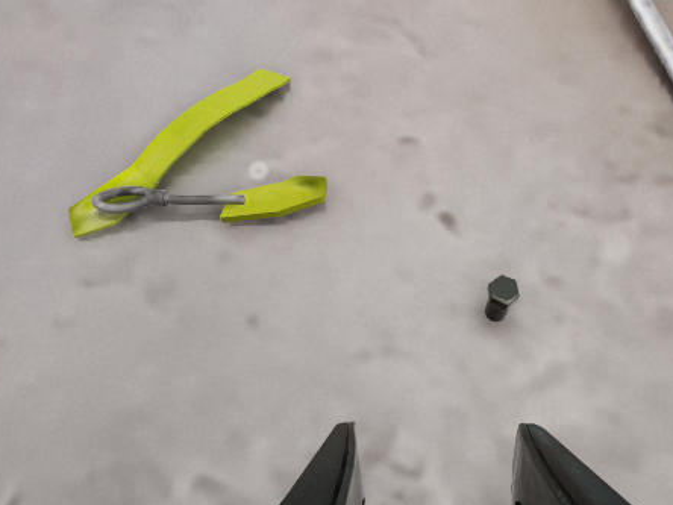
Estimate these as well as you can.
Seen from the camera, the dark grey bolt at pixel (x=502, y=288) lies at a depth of 17.9 cm.
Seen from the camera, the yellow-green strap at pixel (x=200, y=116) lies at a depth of 24.7 cm.
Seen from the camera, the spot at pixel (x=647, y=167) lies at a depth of 21.9 cm.
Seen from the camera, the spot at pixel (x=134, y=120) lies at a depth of 27.1 cm.
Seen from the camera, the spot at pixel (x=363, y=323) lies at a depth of 20.6 cm.
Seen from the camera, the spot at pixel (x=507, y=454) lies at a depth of 17.7 cm.
